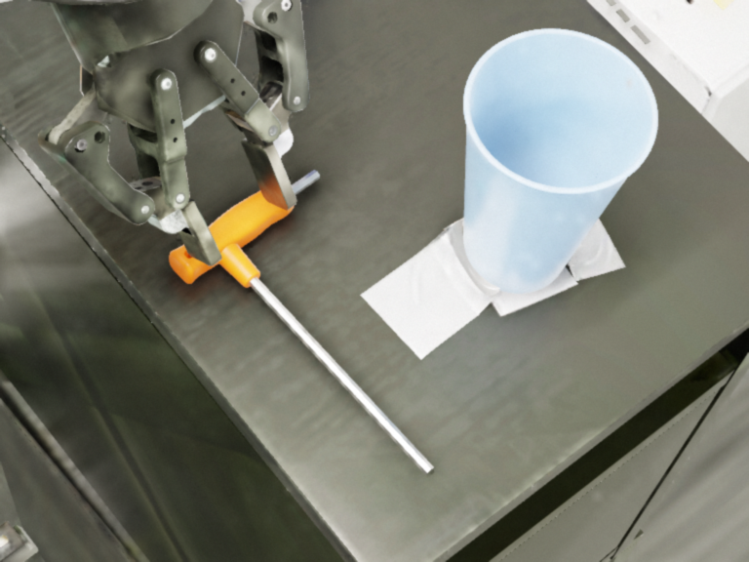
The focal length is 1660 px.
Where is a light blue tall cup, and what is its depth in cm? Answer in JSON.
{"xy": [571, 94], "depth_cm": 81.7}
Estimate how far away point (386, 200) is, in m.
0.893
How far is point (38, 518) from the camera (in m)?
1.593
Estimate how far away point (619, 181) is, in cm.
75.1
